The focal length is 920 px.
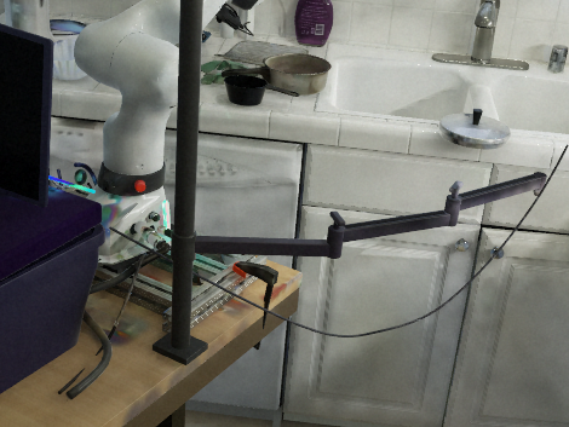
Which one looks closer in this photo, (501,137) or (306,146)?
(501,137)

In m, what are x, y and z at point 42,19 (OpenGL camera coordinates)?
(-0.579, 0.464, -2.224)

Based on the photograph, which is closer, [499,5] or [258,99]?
[258,99]

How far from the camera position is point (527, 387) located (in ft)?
7.481

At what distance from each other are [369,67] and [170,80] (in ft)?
3.421

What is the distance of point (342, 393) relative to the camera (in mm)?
2359

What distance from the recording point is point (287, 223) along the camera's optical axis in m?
2.142

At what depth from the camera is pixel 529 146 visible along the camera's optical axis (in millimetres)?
2005

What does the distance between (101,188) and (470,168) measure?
83.4 cm

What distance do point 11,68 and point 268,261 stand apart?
0.656 meters

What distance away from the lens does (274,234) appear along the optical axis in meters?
2.158

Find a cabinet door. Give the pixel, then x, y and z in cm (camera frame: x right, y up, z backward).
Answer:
(567, 341), at (68.4, -31.0, -221.4)

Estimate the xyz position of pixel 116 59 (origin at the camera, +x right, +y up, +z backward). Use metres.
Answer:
(-0.287, 0.263, -1.587)

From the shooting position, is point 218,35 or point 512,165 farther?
point 218,35

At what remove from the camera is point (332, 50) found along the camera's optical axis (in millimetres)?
2520

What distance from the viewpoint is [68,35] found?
2276mm

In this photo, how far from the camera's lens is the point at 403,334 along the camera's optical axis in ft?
7.414

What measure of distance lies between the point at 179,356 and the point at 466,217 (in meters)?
0.887

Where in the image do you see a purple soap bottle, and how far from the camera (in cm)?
[319, 18], 249.5 cm
